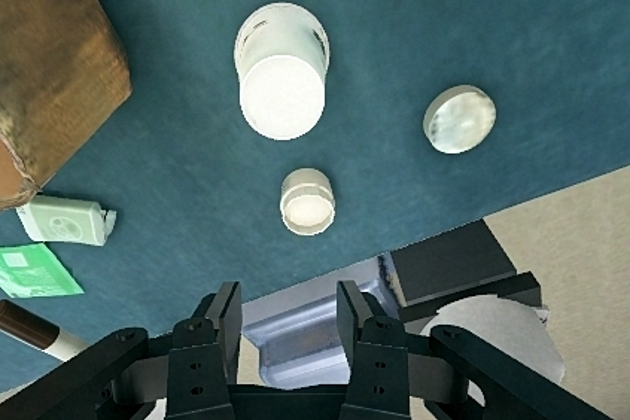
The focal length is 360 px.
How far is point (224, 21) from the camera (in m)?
0.27
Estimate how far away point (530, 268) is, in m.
1.55
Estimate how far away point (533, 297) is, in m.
0.45
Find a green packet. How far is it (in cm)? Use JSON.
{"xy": [2, 265], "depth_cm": 42.7}
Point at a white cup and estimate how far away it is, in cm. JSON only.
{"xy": [271, 97], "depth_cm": 22.5}
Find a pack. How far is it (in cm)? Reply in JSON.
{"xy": [76, 216], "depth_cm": 36.2}
